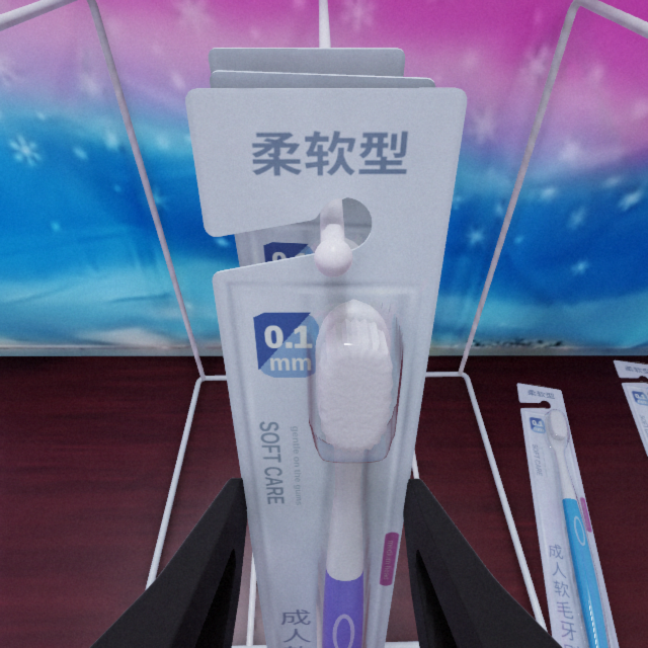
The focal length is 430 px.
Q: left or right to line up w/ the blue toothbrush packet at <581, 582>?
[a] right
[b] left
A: a
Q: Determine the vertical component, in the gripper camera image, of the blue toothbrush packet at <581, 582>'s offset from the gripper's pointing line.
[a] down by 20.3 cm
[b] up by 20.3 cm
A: a
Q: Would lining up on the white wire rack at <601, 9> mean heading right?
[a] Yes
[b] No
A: a
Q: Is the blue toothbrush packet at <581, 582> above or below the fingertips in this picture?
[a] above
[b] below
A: b
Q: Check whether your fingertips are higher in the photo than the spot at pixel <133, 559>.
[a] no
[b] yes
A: b
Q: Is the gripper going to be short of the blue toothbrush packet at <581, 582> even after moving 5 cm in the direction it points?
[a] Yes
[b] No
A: a
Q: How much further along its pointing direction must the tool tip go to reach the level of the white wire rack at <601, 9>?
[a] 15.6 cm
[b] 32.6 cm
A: a
